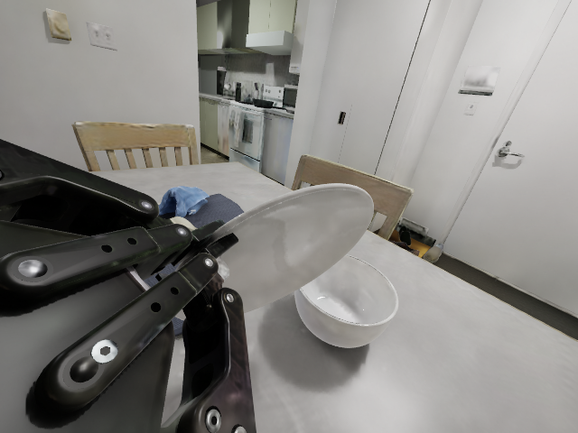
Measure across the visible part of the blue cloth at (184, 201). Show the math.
Physical size: about 11.9 cm
Edges: (161, 199), (205, 203)
Apparent size = sqrt((205 - 161)^2 + (203 - 199)^2) = 44 px
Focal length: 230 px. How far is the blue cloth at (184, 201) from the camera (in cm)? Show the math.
Depth = focal length * physical size / apparent size = 230 * 11.9 / 44 = 62.2 cm
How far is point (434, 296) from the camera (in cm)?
47.3
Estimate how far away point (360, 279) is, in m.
0.413
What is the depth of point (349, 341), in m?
0.301
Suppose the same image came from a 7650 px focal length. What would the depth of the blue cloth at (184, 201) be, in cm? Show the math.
Depth = focal length * physical size / apparent size = 7650 * 11.9 / 44 = 2069.0 cm
